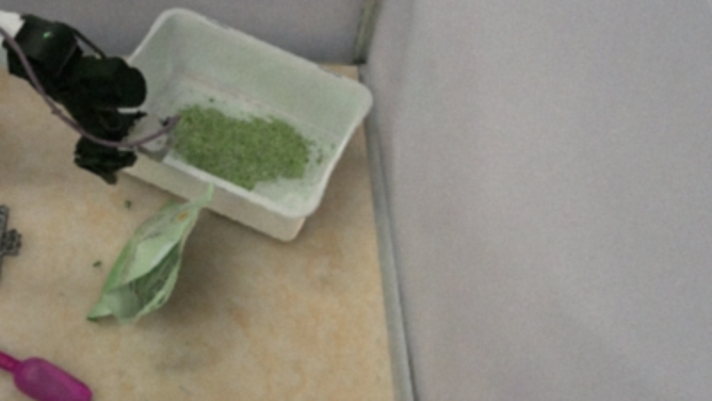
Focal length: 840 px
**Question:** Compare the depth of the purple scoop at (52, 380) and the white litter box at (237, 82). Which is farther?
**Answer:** The white litter box

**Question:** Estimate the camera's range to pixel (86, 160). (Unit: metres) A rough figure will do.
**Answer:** 1.3 meters

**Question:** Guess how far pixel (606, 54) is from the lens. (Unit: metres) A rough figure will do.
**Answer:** 0.7 meters

